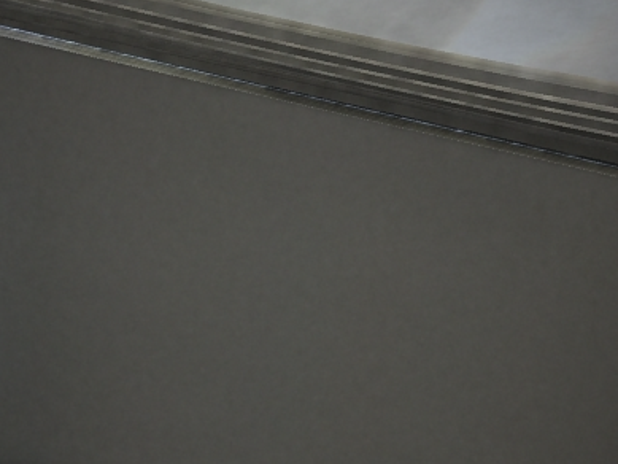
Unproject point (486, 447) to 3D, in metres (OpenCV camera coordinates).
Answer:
(0.028, 0.033, 0.537)

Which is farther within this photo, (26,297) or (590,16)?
(26,297)

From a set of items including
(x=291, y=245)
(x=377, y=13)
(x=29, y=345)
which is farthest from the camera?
(x=29, y=345)

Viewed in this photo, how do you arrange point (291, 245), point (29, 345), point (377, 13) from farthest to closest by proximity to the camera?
point (29, 345)
point (291, 245)
point (377, 13)

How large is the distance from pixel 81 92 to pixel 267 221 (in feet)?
0.113

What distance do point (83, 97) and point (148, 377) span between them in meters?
0.064

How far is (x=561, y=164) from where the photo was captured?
1.586ft

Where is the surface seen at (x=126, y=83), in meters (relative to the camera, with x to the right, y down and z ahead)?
(-0.026, -0.021, 0.492)

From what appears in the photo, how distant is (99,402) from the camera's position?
55.1 centimetres

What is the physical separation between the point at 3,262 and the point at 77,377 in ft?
0.091

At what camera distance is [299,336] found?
0.526 metres

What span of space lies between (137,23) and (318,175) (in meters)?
0.035

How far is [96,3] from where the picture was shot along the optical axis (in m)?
0.488

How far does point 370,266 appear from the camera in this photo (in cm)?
51.0

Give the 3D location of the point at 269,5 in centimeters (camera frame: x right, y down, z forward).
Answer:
(-0.6, -3.2, 48.0)

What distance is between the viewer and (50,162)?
0.509 metres

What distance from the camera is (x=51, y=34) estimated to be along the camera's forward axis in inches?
19.45

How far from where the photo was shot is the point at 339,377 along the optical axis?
0.532m

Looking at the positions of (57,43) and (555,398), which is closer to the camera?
(57,43)

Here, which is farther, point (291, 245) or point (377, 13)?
point (291, 245)

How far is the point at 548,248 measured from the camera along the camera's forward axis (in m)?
0.498

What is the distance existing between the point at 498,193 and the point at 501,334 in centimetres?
3.2

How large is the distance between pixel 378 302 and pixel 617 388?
3.8 centimetres
